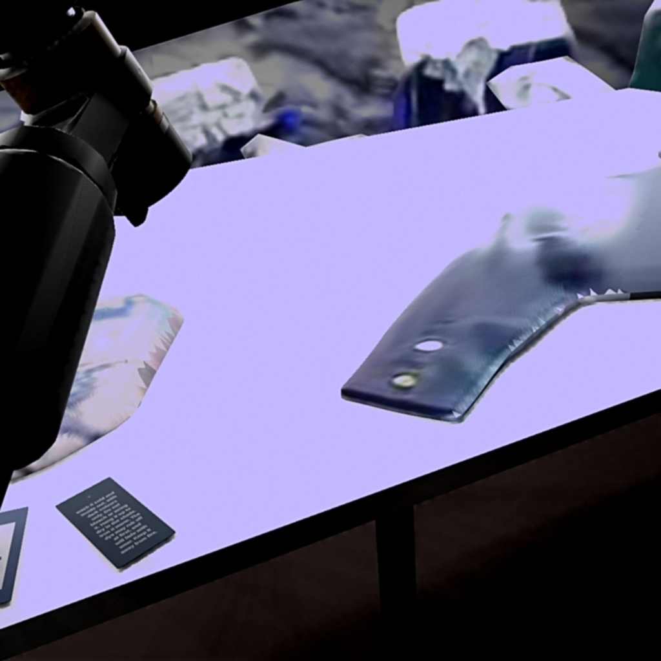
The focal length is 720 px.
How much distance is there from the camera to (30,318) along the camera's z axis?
0.242 metres

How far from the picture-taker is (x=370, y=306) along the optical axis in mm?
1026

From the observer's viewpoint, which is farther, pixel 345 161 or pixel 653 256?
pixel 345 161

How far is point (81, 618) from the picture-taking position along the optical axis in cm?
58.1

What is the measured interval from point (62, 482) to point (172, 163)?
417 millimetres

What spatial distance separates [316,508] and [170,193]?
117.7 cm

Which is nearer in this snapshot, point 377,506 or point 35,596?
point 35,596

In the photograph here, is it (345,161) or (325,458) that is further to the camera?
(345,161)

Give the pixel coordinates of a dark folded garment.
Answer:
[592, 254]

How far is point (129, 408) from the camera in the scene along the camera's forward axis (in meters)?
0.815

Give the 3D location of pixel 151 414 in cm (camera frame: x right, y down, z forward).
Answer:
(-20.3, 9.5, 81.5)

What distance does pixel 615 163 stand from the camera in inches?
63.01

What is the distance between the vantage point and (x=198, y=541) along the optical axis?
623 millimetres

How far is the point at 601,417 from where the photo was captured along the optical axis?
757 millimetres

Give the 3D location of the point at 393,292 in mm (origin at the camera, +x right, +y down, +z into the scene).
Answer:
(93, -56, 1064)

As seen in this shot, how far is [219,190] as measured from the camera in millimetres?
1661

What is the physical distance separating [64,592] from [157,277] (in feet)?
2.244

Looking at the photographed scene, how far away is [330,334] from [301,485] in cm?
31.5
